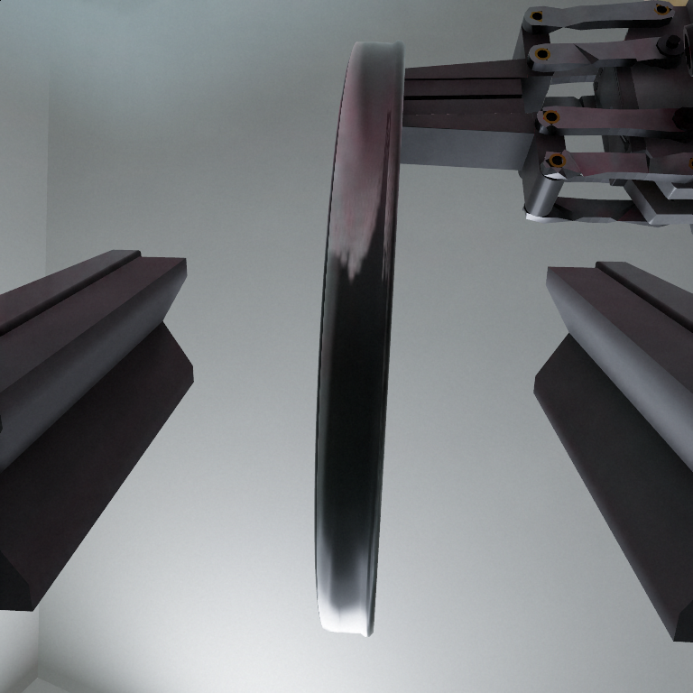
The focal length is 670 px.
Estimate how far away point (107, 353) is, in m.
0.08
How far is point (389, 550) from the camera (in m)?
1.44
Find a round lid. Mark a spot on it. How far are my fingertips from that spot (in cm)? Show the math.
Where the fingertips would meet: pixel (364, 318), depth ≈ 11.2 cm
Round lid: pixel (352, 285), depth ≈ 14.1 cm
Ahead = object depth − fingertip depth = 14.1 − 11.2 = 2.9 cm
Right of the fingertips ≈ -0.2 cm
Down from the fingertips ≈ -0.8 cm
Total distance = √(ahead² + right² + down²) = √(2.9² + (-0.2)² + (-0.8)²) = 3.0 cm
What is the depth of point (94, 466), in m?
0.07
